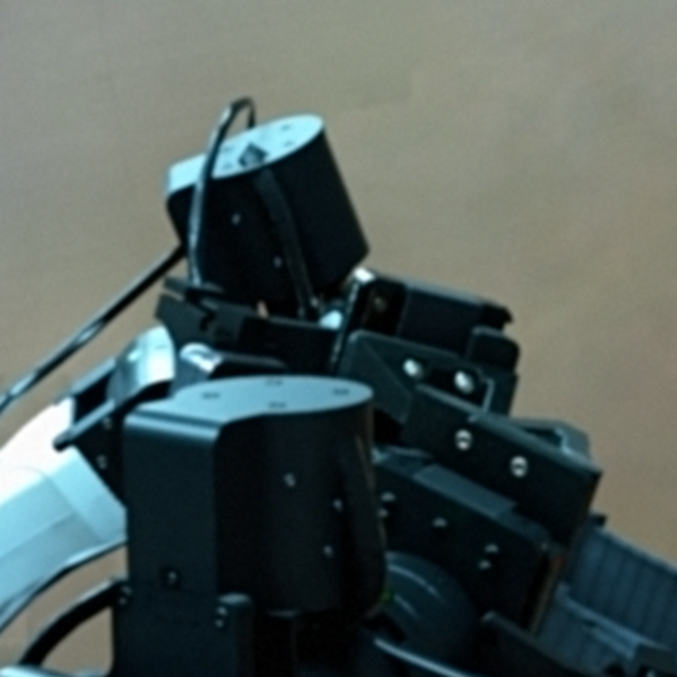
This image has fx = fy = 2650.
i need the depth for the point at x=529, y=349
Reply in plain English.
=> Looking through the camera, the point at x=529, y=349 is about 1.76 m away.
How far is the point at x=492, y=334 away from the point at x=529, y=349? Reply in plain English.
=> Measured in 3D, the distance from the point at x=492, y=334 to the point at x=529, y=349 is 0.74 m.
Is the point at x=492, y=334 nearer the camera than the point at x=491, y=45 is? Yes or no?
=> Yes.
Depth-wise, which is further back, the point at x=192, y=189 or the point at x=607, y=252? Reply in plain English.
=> Comparing the point at x=192, y=189 with the point at x=607, y=252, the object at greater depth is the point at x=607, y=252.
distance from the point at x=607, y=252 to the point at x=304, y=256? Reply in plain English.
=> Straight-line distance, the point at x=607, y=252 to the point at x=304, y=256: 0.70 m.
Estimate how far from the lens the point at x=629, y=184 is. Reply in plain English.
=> The point at x=629, y=184 appears at a camera distance of 1.74 m.
